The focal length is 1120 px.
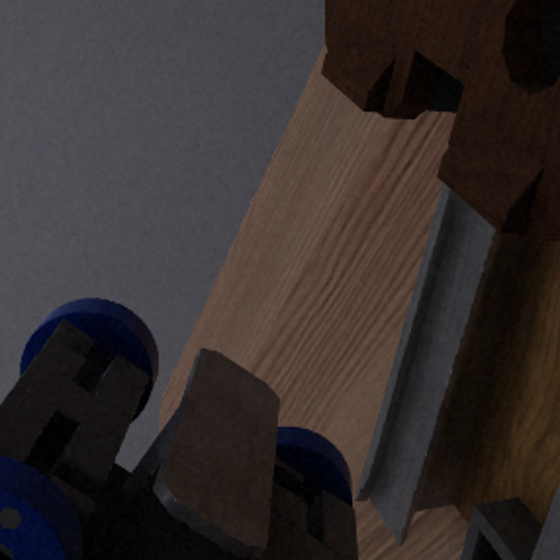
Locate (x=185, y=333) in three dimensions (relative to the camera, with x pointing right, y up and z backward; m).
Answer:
(-0.114, -0.064, -1.348)

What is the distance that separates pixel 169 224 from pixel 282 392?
2.290 feet

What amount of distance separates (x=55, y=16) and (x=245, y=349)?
2.055 feet

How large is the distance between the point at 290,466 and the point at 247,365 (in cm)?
39.3

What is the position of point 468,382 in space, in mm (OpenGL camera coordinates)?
(68, -37, -406)

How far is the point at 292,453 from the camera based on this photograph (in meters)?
0.272

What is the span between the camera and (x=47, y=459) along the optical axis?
221 millimetres

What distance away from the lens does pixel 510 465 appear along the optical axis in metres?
0.403

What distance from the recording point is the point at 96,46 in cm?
119.0

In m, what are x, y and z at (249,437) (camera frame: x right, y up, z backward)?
(-0.006, -0.032, -0.232)

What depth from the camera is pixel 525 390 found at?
0.390 metres

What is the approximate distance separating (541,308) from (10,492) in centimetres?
23.9

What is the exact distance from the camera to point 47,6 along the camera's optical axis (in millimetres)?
1156

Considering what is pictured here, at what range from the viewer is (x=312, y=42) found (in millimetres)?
1284

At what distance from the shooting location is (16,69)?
3.824 ft

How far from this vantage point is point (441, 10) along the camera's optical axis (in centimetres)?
28.0
